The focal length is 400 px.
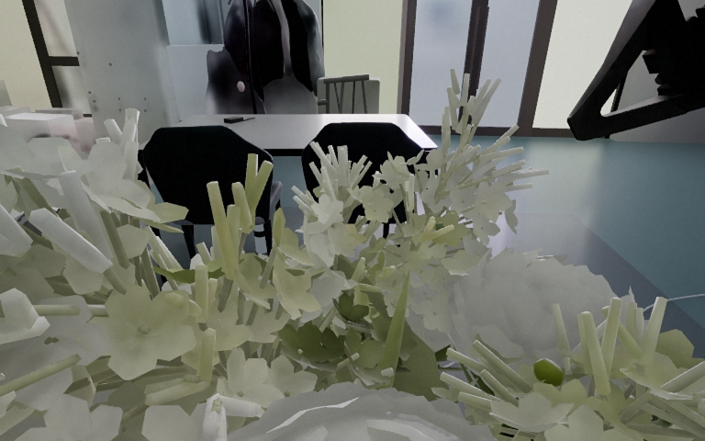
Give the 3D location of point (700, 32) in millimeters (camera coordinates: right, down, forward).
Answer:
(176, -95, 202)

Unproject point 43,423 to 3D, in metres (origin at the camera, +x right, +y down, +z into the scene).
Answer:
(-0.038, 0.025, 0.049)

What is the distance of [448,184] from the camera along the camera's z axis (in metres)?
0.104

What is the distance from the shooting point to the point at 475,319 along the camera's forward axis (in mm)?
84

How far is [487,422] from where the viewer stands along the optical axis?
2.60 inches

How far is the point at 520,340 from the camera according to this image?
0.076m

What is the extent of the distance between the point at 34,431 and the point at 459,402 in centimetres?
146.0

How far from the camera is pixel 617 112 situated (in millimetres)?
209

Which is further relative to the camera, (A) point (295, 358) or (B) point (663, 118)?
(B) point (663, 118)

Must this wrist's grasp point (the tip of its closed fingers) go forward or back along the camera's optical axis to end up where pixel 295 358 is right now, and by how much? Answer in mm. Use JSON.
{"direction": "back", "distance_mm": 30}

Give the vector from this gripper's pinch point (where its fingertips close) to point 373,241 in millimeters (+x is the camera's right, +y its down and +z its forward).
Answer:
(9, -47, 20)

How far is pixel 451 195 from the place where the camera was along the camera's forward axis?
10.1 centimetres

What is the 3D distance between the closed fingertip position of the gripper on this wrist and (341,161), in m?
0.068

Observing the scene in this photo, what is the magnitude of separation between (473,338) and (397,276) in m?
0.030

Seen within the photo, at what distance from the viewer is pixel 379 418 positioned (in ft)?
0.142

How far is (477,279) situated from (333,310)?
0.109ft

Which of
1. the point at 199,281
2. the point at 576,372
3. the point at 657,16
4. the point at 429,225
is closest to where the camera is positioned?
the point at 199,281

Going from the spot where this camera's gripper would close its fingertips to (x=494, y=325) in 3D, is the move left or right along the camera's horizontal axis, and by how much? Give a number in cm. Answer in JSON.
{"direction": "right", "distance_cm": 3.0}

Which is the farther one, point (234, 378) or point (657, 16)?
point (657, 16)

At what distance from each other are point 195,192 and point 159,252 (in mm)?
1555

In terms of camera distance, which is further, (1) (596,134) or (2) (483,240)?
(1) (596,134)

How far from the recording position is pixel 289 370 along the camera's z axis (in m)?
0.063

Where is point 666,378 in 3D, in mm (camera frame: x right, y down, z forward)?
(43, 21, 54)

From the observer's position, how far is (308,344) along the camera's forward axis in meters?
0.071

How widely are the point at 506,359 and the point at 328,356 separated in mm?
34

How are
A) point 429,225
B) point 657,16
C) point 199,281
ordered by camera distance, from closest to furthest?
point 199,281, point 429,225, point 657,16
